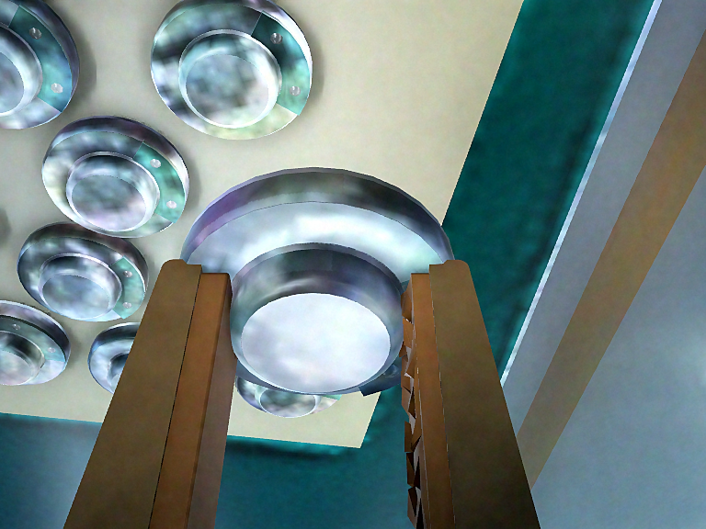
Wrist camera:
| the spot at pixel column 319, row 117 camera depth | 175 mm. |
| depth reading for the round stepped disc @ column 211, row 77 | 155 mm. |
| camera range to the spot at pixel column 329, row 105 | 173 mm. |
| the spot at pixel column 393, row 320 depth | 85 mm. |
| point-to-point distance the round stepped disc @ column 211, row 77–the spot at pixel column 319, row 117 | 29 mm. |
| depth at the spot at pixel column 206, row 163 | 185 mm. |
